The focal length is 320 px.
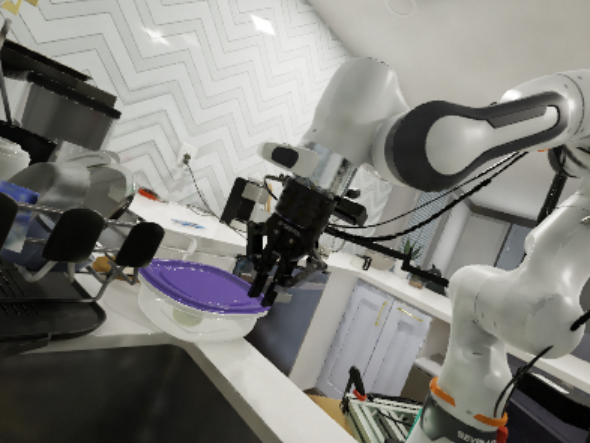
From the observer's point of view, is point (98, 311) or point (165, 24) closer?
point (98, 311)

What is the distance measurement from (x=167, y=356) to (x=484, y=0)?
67.90 inches

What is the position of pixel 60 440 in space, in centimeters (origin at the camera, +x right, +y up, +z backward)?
(-25.8, -25.2, -40.0)

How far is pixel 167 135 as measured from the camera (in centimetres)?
163.4

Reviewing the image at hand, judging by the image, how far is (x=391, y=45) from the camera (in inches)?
75.37

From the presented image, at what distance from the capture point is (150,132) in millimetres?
1588

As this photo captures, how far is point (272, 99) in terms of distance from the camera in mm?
1927

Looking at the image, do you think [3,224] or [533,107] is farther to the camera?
[533,107]

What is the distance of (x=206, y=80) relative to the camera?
65.79 inches

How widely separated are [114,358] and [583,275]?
659 mm

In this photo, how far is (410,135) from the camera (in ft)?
1.076

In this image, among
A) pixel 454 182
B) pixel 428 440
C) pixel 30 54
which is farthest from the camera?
pixel 30 54

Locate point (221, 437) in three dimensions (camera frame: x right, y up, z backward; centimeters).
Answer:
(-7.5, -24.2, -36.3)

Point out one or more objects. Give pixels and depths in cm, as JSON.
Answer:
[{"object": "cabinet door", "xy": [362, 310], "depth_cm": 186.7}, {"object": "clear plastic container", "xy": [228, 329], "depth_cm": 44.8}]

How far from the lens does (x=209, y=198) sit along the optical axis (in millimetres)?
1858

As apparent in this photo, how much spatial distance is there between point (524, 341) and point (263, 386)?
1.152 ft

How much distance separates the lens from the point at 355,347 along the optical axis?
6.042ft

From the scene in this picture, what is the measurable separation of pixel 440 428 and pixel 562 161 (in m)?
0.517
